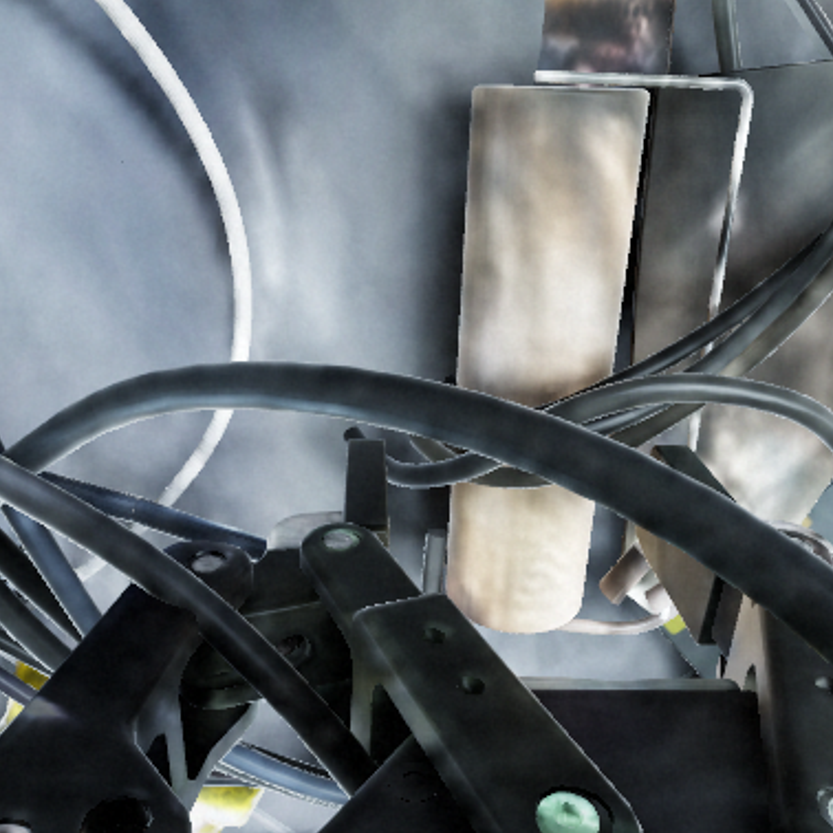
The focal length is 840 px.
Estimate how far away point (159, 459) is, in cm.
21.1
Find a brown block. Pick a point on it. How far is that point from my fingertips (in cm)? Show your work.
Where the fingertips would meet: at (509, 476), depth ~ 17.0 cm
Brown block: at (549, 155), depth ~ 15.3 cm
Ahead = object depth - fingertip depth = 15.3 - 17.0 = -1.7 cm
Right of the fingertips ~ 0.5 cm
Down from the fingertips ~ -5.8 cm
Distance = sqrt(ahead**2 + right**2 + down**2) = sqrt((-1.7)**2 + 0.5**2 + (-5.8)**2) = 6.1 cm
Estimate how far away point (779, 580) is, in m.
0.062
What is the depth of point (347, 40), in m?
0.173
